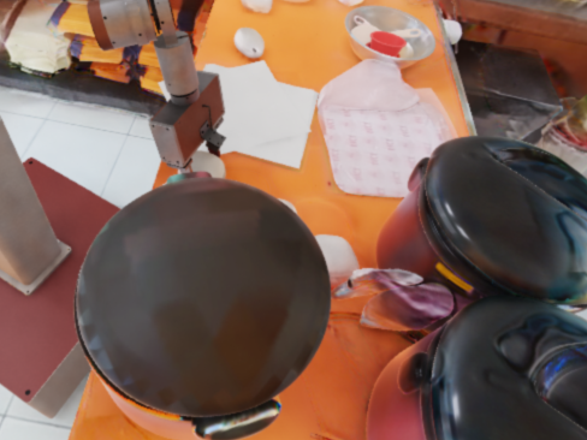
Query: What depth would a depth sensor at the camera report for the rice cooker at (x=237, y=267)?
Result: 422 millimeters
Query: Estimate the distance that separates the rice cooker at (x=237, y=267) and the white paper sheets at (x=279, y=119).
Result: 564 millimeters
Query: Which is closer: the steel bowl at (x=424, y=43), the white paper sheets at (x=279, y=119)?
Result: the white paper sheets
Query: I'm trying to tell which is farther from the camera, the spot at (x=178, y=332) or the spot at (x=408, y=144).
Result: the spot at (x=408, y=144)
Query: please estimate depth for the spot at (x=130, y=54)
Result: 1689 millimeters
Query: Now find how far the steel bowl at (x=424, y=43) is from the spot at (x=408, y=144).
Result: 346 millimeters
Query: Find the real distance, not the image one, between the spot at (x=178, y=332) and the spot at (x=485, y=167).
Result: 458 millimeters
